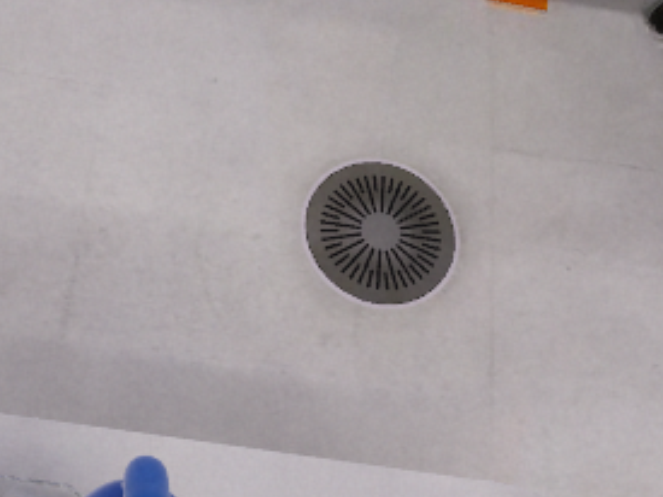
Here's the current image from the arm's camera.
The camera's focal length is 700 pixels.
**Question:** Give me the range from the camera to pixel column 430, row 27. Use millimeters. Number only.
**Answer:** 1237

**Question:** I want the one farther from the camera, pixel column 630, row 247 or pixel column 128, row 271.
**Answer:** pixel column 630, row 247

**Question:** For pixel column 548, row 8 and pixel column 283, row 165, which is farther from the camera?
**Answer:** pixel column 548, row 8

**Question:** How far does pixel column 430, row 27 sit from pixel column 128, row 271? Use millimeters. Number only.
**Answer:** 645

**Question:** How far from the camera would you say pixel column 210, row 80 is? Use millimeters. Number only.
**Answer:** 1085

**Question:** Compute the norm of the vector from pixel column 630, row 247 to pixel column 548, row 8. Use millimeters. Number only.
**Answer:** 428

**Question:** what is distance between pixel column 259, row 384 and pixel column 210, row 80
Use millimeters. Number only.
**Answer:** 472

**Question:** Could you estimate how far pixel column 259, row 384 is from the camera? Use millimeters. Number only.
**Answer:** 931

